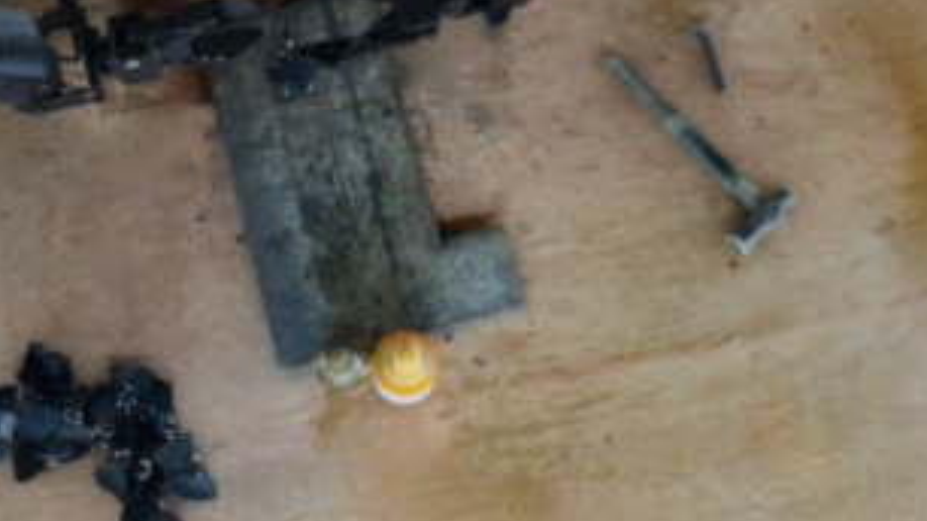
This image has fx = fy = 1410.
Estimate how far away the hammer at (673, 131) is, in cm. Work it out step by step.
Physical size ≈ 28.4 cm
Edges: (603, 61), (771, 229)
Size in pixels = √((771 - 603)² + (229 - 61)²) = 238 px
Distance from the camera = focal length × physical size / size in pixels = 1410 × 28.4 / 238 = 168.3 cm
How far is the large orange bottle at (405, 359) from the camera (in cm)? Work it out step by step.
Physical size ≈ 8.0 cm
Edges: (405, 330), (405, 402)
Size in pixels = 402 - 330 = 72 px
Distance from the camera = focal length × physical size / size in pixels = 1410 × 8.0 / 72 = 156.7 cm
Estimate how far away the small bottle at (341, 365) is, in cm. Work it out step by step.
Physical size ≈ 6.3 cm
Edges: (315, 365), (372, 365)
Size in pixels = 372 - 315 = 57 px
Distance from the camera = focal length × physical size / size in pixels = 1410 × 6.3 / 57 = 155.8 cm
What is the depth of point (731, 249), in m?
1.680
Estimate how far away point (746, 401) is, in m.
1.643
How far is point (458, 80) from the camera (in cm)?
173.1
